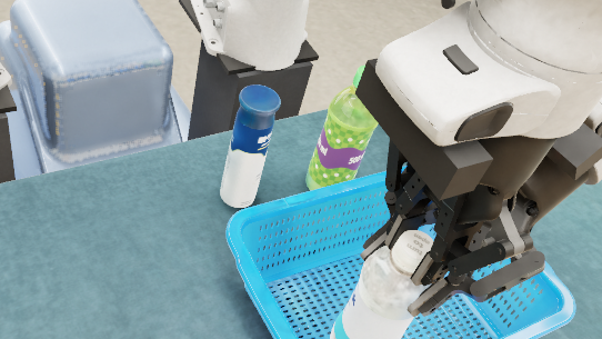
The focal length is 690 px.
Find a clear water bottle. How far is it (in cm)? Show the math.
Position in the image: (391, 287)
Opposite edges: (349, 298), (406, 328)
Apparent size = sqrt((406 - 349)^2 + (328 - 298)^2) = 64 px
True size ≈ 5.3 cm
Distance from the camera = focal length * true size / apparent size = 690 * 5.3 / 64 = 57.1 cm
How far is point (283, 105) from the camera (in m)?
1.207
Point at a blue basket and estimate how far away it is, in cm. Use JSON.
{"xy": [555, 306], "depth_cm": 80.0}
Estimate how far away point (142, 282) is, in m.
0.826
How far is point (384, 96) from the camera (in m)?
0.395
